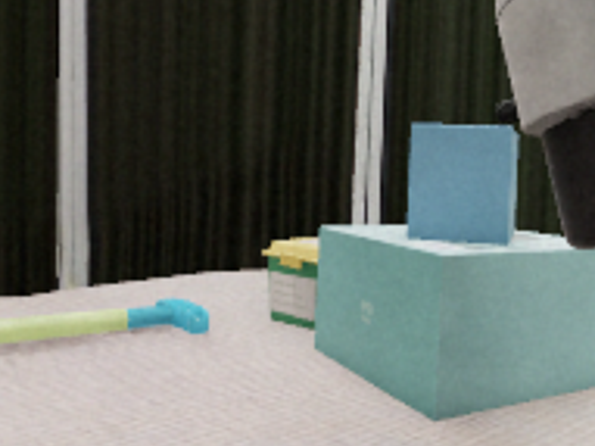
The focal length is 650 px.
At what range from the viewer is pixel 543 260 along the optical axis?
392 millimetres

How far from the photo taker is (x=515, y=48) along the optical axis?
22.7cm

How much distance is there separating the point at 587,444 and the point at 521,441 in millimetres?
35

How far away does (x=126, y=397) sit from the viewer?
0.41 m

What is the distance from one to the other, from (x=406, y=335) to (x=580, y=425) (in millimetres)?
113

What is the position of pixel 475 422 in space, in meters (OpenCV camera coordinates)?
(0.104, 0.115, 0.367)

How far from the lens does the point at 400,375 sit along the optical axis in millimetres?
400

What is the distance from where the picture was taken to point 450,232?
425 millimetres

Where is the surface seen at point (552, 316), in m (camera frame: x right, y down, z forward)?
(0.166, 0.061, 0.400)

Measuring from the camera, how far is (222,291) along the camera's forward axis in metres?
0.74

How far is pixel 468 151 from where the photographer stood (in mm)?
416

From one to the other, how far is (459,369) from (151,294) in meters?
0.42

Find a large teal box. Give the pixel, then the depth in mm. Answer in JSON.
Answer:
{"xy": [437, 316], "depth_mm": 364}

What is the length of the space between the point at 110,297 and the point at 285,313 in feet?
0.67

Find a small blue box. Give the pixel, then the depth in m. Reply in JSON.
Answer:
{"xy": [453, 163], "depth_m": 0.421}

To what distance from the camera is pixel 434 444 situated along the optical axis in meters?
0.34
